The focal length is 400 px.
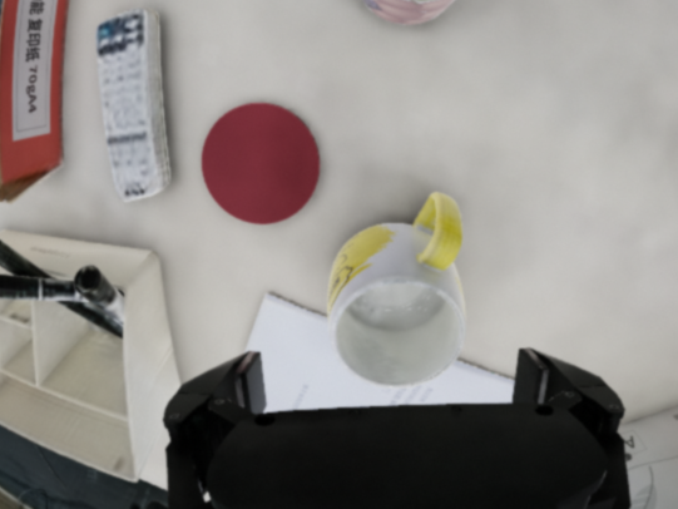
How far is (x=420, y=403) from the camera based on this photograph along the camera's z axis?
35.9 cm

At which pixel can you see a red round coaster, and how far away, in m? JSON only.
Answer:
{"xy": [241, 151], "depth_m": 0.275}

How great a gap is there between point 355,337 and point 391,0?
222 millimetres

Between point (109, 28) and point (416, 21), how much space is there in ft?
0.718

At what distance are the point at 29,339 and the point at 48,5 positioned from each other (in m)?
0.317

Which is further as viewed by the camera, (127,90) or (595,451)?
(127,90)

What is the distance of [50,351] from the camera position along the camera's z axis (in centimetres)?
29.4

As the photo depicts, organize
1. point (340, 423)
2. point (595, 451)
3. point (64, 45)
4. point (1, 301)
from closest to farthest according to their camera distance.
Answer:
point (595, 451) → point (340, 423) → point (64, 45) → point (1, 301)

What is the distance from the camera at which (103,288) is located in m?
0.238

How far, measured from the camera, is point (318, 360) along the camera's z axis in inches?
13.63

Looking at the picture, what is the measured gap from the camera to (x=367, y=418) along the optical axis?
88 mm

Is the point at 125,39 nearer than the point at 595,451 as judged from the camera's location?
No

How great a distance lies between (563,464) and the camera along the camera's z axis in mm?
63

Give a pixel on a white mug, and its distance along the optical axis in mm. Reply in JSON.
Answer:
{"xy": [422, 326], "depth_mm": 302}

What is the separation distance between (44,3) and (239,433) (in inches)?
13.64

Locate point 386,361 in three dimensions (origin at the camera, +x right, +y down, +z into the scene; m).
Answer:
(0.033, 0.076, 0.271)

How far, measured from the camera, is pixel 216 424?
0.115 m

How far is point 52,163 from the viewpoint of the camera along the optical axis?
27.8cm

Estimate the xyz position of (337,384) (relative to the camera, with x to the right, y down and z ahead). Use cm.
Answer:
(-0.2, 12.1, 35.6)

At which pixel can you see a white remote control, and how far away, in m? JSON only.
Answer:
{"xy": [138, 178], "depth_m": 0.267}
